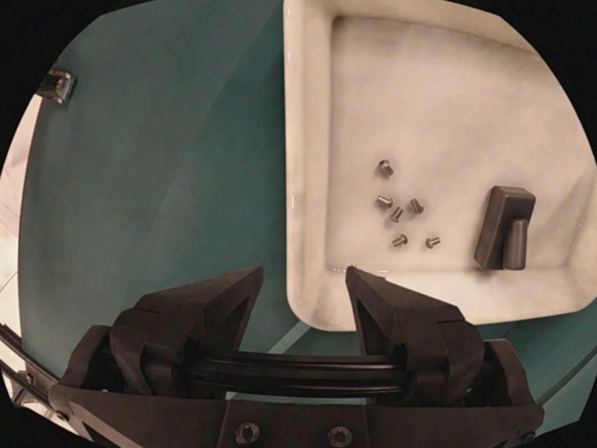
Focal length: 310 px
Input: How far is it from the dark grey block @ (510,243) over to the spot at pixel (69,319)? I need it in millimetres. Tell me briefly.
Output: It's about 431 millimeters.
Input: Is the spot at pixel (69,319) less than 160 millimeters out from the lens?
Output: No
Input: In the actual world, the spot at pixel (516,2) is how far from the spot at pixel (57,385)? I need it in millimetres. Tell me briefly.
Output: My estimate is 117 millimeters.
Input: I want to know how far the spot at pixel (289,278) is from the camera. I need it in millimetres. Tell me briefly.
Output: 181 millimeters, roughly.
Input: Is the dark grey block @ (510,243) nearer to the point the photo was taken from than the spot at pixel (57,385)?
Output: No
Input: From where the camera sits, does the spot at pixel (516,2) lie nearer than the spot at pixel (586,339)?
Output: Yes
Input: the depth at the spot at pixel (318,123)? I need it in millimetres. Tell me briefly.
Output: 161 millimeters.
Input: So is the spot at pixel (347,2) further from the camera than 200 millimeters, would you say?
Output: No
